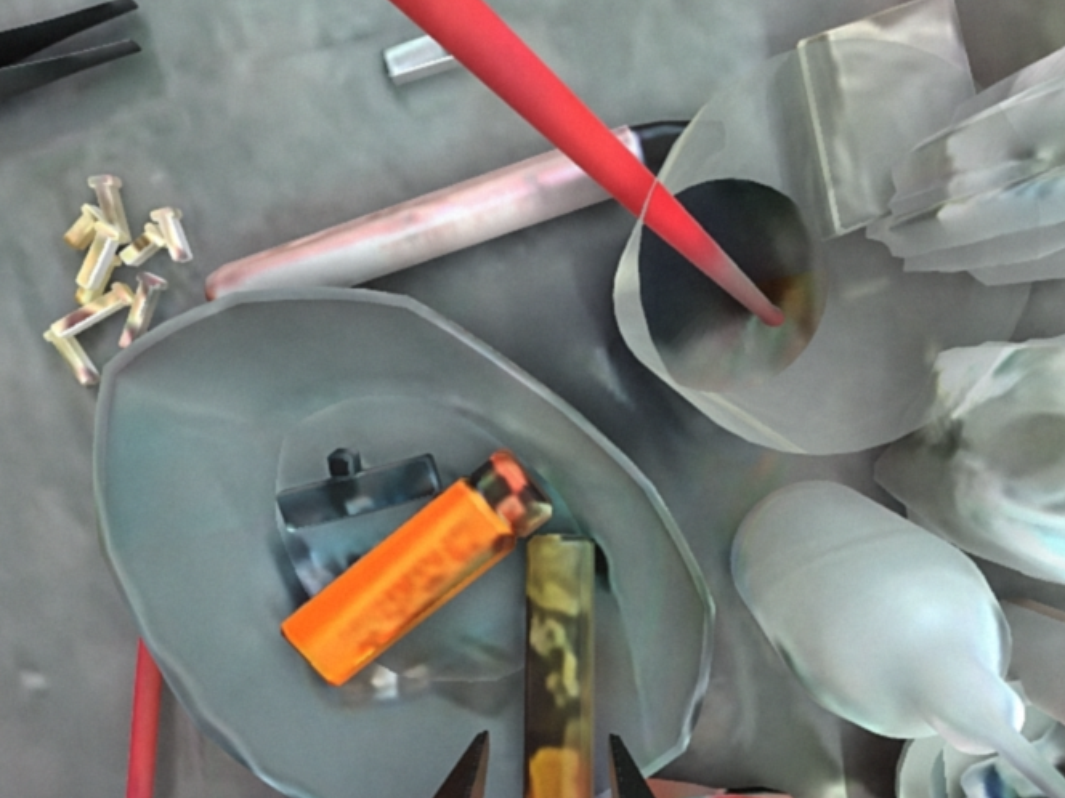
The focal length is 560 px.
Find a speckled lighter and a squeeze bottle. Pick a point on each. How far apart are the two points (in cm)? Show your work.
Speckled lighter: at (547, 715), depth ~ 14.7 cm
Squeeze bottle: at (810, 548), depth ~ 12.7 cm
Gap across the image ~ 7.7 cm
Depth gap = 14.7 - 12.7 = 2.0 cm
Total distance = sqrt(gap across the image**2 + depth gap**2) = sqrt(7.7**2 + 2.0**2) = 8.0 cm
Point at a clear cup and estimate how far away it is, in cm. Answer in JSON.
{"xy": [879, 172], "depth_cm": 10.1}
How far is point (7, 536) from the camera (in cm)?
16.8
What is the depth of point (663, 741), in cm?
15.0
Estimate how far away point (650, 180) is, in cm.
8.8
